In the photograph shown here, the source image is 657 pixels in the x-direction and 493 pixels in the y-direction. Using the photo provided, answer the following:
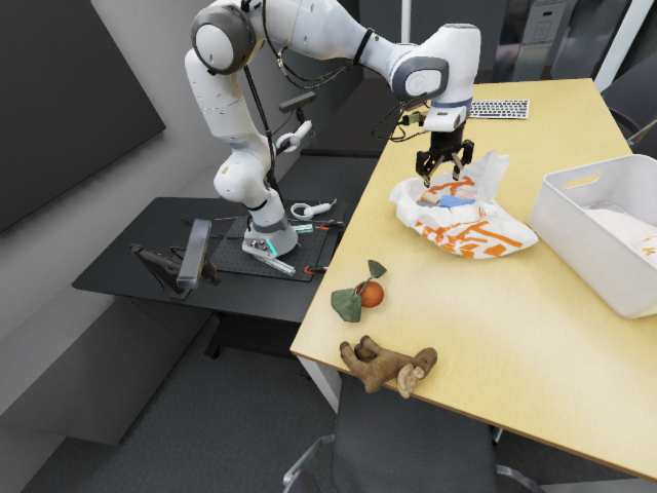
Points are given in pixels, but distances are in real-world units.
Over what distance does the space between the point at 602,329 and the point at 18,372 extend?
6.823 feet

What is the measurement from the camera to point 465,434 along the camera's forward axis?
2.387 ft

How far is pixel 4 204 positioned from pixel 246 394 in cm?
150.2

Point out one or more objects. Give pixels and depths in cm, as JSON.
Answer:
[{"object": "brown moose toy", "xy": [410, 367], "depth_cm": 58.0}, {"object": "white plastic bag", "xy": [489, 221], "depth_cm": 76.4}, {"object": "keyboard", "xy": [516, 113], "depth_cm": 131.3}]

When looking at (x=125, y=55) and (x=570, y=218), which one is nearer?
(x=570, y=218)

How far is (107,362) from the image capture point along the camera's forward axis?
1384 mm

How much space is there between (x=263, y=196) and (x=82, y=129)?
1.33 meters

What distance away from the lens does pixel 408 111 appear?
1552 millimetres

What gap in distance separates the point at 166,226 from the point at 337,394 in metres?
1.11

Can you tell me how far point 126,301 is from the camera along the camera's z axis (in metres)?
1.42

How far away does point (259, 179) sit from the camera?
30.99 inches

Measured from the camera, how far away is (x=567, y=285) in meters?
0.71

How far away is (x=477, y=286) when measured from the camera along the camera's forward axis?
75.3 centimetres

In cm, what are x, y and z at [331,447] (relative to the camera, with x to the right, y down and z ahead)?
(1.3, 102.0, 137.6)

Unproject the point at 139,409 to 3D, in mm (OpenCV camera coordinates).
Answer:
(-1112, 955, 1589)

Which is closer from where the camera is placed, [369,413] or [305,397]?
[369,413]

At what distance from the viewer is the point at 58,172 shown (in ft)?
4.47

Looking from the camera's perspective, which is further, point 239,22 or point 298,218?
point 298,218
